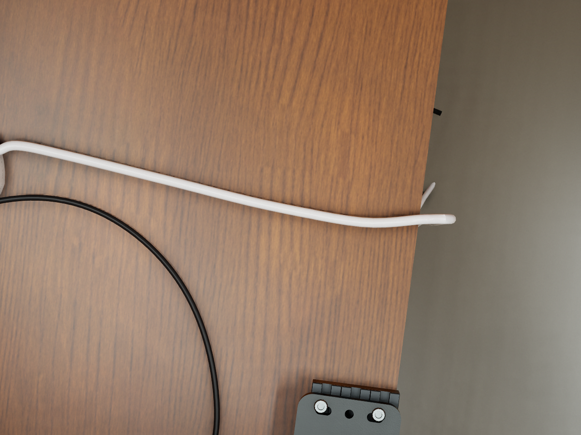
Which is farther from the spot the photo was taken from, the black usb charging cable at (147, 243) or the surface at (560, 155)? surface at (560, 155)
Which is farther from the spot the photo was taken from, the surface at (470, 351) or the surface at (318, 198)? surface at (470, 351)
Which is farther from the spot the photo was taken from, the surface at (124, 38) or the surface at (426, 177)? surface at (426, 177)
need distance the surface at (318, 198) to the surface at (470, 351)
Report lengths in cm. 78
